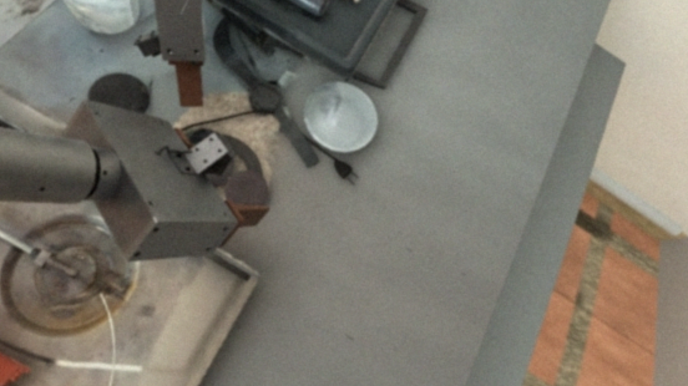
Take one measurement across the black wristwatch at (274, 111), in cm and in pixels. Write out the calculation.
Real span: about 25.4 cm
Opposite edges: (217, 24), (310, 166)
Span in the image = sqrt((310 - 217)^2 + (166 - 24)^2) = 170 px
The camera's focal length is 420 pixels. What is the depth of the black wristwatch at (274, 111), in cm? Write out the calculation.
Depth = focal length * real span / span in the image = 420 * 25.4 / 170 = 62.8 cm
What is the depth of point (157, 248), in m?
0.327
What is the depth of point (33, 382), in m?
0.450
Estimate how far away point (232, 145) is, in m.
0.594
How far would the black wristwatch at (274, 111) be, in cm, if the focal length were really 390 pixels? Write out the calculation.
Depth = focal length * real span / span in the image = 390 * 25.4 / 170 = 58.3 cm
